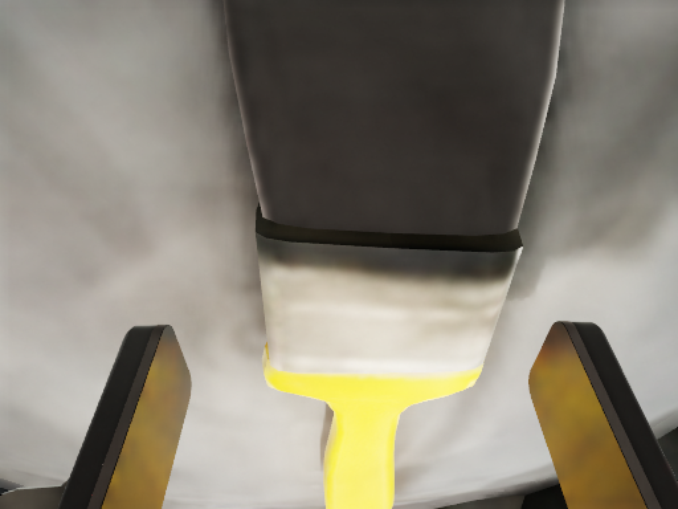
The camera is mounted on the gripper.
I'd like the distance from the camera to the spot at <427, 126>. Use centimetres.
6.0cm
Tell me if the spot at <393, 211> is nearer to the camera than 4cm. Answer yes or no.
no
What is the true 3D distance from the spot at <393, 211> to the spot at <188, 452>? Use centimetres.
13.0cm
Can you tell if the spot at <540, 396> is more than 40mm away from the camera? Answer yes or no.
yes
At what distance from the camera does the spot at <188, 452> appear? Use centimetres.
15.9cm
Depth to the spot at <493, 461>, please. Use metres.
0.164m
